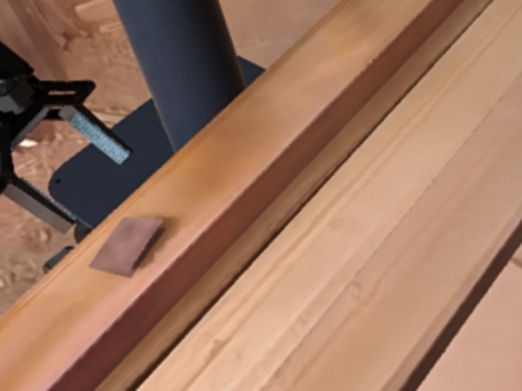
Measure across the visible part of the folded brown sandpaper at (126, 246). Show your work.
Real size ~ 6.4 cm
Edges: (108, 272), (147, 218)
Apparent size = sqrt((147 - 108)**2 + (272 - 218)**2) = 67 px
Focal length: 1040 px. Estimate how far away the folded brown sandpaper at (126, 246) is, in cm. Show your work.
Depth = focal length * real size / apparent size = 1040 * 6.4 / 67 = 99.3 cm
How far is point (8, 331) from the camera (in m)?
0.923
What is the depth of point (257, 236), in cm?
103.8
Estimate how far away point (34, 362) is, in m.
0.894
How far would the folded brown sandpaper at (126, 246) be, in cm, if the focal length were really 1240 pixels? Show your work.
Depth = focal length * real size / apparent size = 1240 * 6.4 / 67 = 118.4 cm
